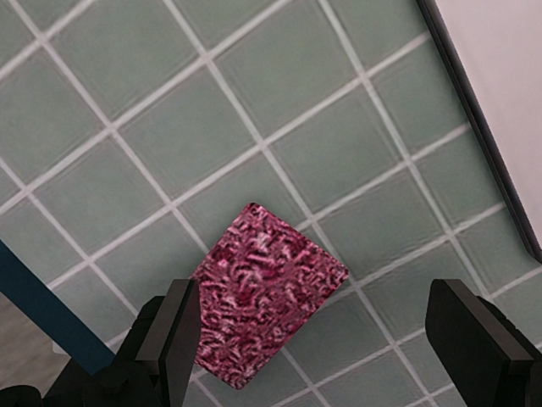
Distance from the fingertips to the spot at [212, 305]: 6.8cm.
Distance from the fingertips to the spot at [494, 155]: 9.2cm.
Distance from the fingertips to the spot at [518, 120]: 10.3cm.
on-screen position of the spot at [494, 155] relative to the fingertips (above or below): Above.
